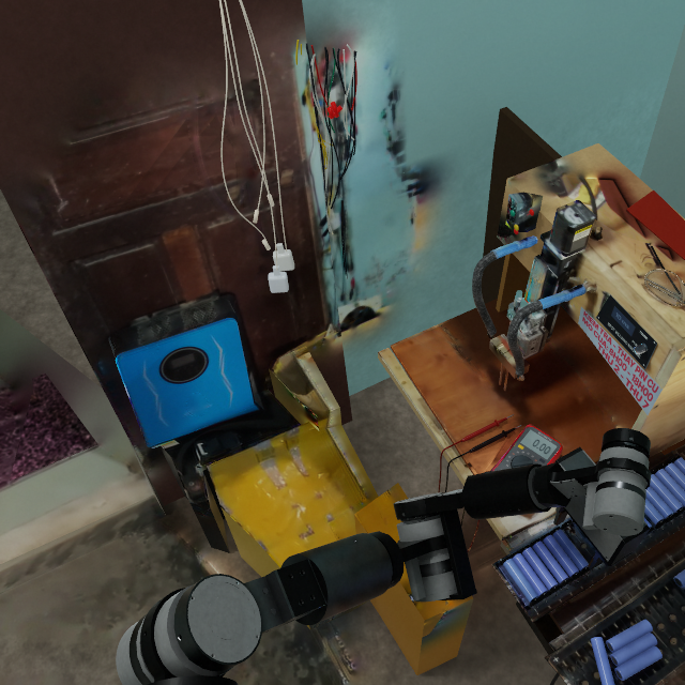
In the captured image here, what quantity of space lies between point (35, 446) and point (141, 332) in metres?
0.692

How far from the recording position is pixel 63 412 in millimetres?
2141

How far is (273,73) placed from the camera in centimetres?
139.4

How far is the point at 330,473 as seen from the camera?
5.863 feet

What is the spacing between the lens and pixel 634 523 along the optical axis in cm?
84.1

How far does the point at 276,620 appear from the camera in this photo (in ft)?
2.799

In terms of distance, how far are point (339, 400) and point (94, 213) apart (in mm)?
965

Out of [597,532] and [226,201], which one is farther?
[226,201]

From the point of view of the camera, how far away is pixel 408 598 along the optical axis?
4.912ft

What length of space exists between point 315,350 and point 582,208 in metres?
1.007

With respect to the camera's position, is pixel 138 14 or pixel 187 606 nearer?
pixel 187 606

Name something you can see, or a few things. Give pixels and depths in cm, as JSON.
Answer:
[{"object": "welding cables", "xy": [512, 340], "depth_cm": 112.2}, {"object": "spot welder control panel", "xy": [624, 332], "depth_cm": 109.4}, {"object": "purple floor mat", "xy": [48, 419], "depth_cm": 213.0}, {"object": "blue inverter", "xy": [170, 369], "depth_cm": 169.8}]

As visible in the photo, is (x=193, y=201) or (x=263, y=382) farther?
(x=263, y=382)

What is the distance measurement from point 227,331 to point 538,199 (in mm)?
805

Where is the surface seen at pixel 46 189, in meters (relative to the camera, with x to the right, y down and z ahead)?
(-0.533, -0.275, 1.343)

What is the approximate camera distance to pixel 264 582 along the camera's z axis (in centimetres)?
87.1

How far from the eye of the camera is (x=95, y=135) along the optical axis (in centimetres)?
131.8

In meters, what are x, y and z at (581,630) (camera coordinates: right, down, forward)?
(0.364, 0.439, 1.134)
